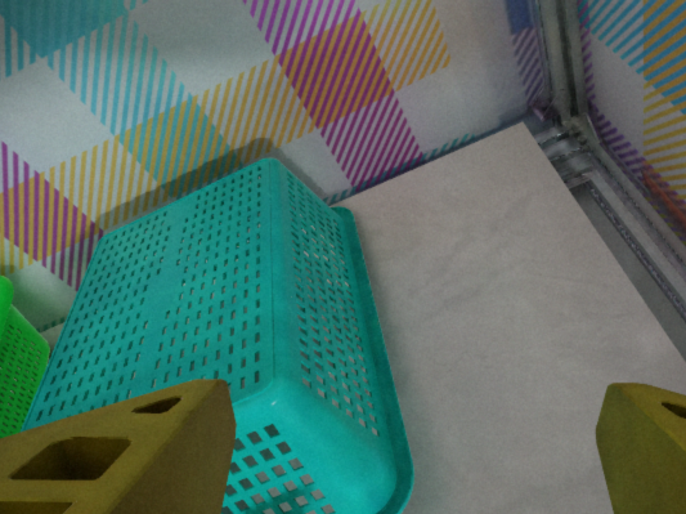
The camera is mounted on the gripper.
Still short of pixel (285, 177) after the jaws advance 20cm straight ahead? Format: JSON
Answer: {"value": true}
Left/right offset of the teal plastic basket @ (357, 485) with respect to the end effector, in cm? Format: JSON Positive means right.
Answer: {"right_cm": -2.0}
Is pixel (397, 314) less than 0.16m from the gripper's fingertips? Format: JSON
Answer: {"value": false}
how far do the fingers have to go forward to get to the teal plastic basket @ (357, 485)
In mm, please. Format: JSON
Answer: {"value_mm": 138}
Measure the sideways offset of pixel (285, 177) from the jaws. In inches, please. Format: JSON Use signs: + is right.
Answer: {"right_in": -3.9}
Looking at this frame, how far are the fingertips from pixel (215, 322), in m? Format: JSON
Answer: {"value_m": 0.283}
